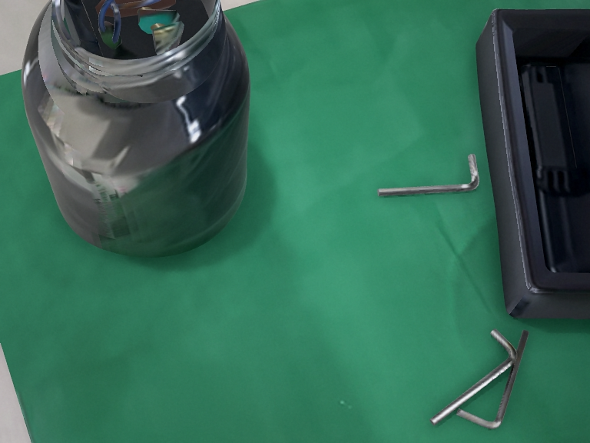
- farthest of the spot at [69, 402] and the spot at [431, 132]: The spot at [431, 132].
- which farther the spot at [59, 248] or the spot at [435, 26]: The spot at [435, 26].
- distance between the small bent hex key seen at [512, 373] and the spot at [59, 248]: 25.0 cm.
